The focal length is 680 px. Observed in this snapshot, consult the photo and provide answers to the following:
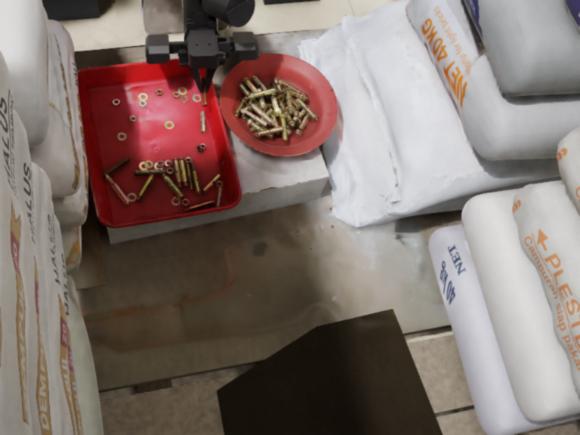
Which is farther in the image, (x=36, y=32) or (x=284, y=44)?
(x=284, y=44)

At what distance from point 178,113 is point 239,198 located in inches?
8.59

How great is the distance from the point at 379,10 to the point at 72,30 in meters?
0.67

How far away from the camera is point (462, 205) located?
134.2cm

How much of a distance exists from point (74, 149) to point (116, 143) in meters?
0.27

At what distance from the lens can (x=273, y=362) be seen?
1.20 metres

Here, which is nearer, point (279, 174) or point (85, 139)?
point (85, 139)

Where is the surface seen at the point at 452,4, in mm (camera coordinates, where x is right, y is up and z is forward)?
(265, 348, 1109)

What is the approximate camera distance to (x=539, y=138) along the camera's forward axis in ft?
3.41

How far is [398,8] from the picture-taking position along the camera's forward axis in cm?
128.4

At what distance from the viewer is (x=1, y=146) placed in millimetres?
512

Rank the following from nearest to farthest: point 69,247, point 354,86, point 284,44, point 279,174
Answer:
point 69,247
point 279,174
point 354,86
point 284,44

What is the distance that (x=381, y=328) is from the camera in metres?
1.26

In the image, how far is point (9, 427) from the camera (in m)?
0.42

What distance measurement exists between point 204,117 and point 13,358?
2.748 feet

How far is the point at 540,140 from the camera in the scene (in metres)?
1.04

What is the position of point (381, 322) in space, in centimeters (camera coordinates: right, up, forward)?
(17.0, -19.4, 126.2)
